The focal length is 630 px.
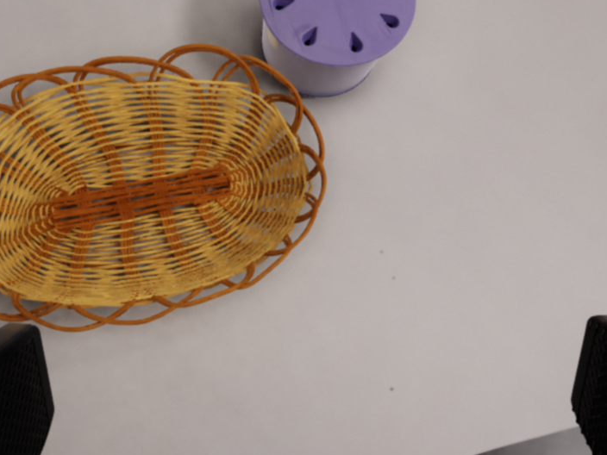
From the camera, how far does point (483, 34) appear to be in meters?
0.37

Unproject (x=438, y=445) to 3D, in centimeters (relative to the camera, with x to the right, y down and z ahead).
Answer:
(7.0, 11.3, 33.0)

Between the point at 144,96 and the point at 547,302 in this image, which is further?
the point at 547,302

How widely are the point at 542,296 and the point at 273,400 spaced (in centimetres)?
15.9

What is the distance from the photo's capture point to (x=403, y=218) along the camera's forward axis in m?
0.35

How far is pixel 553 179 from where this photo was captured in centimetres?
36.5

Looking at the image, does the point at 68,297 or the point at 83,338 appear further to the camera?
the point at 83,338

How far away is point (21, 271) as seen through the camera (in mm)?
298

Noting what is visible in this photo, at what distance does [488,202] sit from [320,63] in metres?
0.13

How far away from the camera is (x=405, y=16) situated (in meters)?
0.31

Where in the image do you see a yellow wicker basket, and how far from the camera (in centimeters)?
(70, 297), 28.6 centimeters

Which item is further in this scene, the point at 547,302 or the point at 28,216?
the point at 547,302

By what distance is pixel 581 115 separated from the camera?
37.4 centimetres

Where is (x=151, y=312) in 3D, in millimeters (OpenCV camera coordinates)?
(-77, 43, 320)

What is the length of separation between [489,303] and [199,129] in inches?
7.17

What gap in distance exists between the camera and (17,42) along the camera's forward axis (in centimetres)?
33.3

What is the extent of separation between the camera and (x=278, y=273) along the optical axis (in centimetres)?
33.3

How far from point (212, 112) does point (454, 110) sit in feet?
0.46
